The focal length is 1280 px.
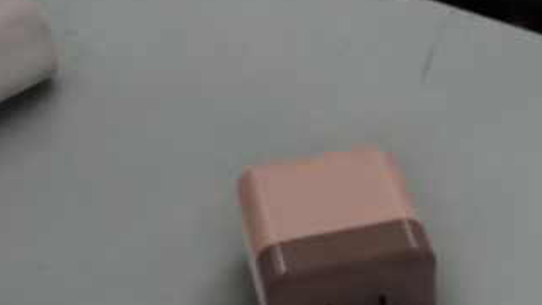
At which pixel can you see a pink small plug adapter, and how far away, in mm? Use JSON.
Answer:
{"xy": [328, 258], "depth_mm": 294}

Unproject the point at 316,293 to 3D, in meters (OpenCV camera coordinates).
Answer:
(0.010, 0.033, 0.293)

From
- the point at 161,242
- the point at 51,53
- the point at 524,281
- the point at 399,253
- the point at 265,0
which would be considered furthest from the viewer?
the point at 265,0

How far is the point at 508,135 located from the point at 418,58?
4.7 cm

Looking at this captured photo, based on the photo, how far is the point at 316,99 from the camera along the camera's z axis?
15.24 inches

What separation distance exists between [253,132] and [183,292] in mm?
67

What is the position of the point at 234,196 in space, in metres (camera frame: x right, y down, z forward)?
(-0.010, 0.012, 0.355)

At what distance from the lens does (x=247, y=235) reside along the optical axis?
0.312 meters

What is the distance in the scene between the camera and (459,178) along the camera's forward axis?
35.4 centimetres

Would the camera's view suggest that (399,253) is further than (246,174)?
No

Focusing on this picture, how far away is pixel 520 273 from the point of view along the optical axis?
1.061 feet

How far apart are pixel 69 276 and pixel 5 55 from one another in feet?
0.274

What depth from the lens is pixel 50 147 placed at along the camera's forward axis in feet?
1.244

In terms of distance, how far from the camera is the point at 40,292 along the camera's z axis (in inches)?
13.06

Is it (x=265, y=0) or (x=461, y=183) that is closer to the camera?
(x=461, y=183)

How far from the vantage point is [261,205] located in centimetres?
31.0

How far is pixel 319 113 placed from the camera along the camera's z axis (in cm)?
38.2

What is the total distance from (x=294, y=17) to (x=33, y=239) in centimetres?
12.5
